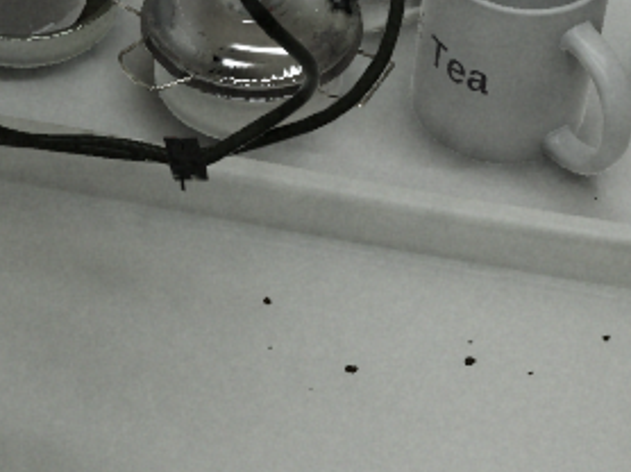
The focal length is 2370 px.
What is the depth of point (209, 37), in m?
1.05
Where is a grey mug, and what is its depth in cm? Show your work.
Location: (518, 32)
Opposite edges: (420, 16), (605, 39)
Apparent size = √((605 - 420)² + (39 - 16)²) = 186 px
True size ≈ 8.5 cm
Depth = focal length × true size / apparent size = 2370 × 8.5 / 186 = 108.3 cm
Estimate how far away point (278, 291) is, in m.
1.01
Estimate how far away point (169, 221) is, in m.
1.03
